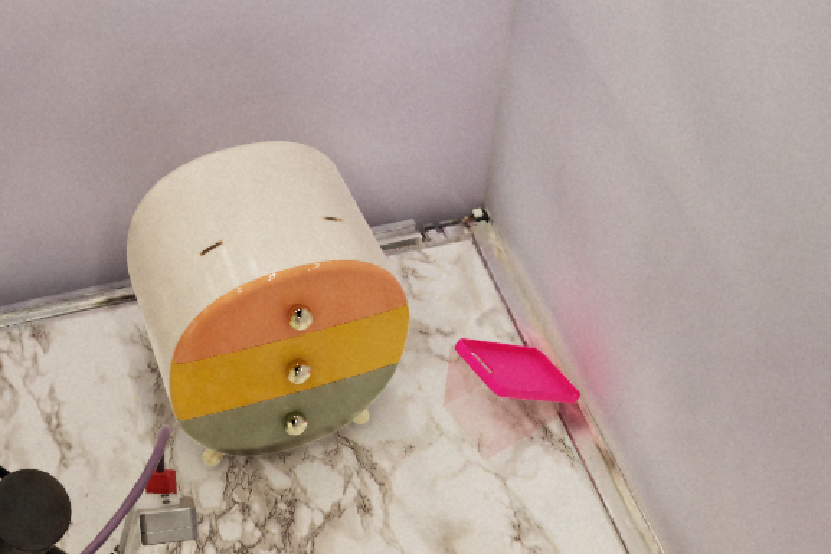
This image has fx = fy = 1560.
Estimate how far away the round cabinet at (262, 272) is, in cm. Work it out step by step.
Actual size ≈ 29.9 cm
Endpoints: (221, 149), (318, 440)
Size in pixels = √((318 − 221)² + (440 − 149)²) = 307 px
Distance from the camera = focal length × actual size ÷ size in pixels = 1560 × 29.9 ÷ 307 = 151.9 cm
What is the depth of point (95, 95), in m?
1.538
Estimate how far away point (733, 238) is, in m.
1.222
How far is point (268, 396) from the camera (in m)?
1.432
